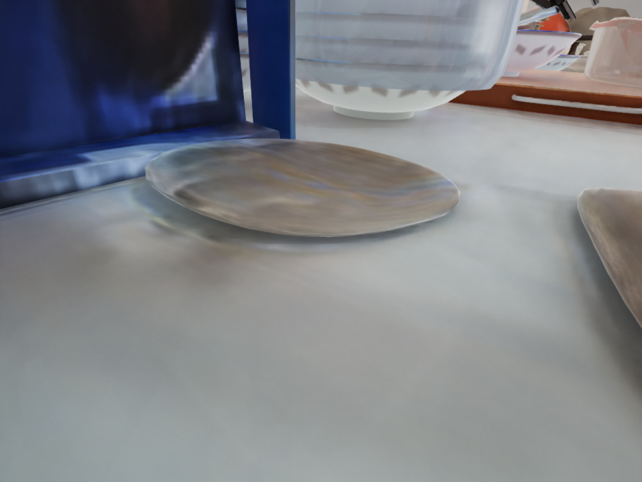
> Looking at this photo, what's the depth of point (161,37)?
16.6 centimetres
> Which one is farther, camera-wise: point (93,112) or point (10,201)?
point (93,112)
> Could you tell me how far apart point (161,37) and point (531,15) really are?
93.9 centimetres
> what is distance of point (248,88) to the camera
32.1 centimetres
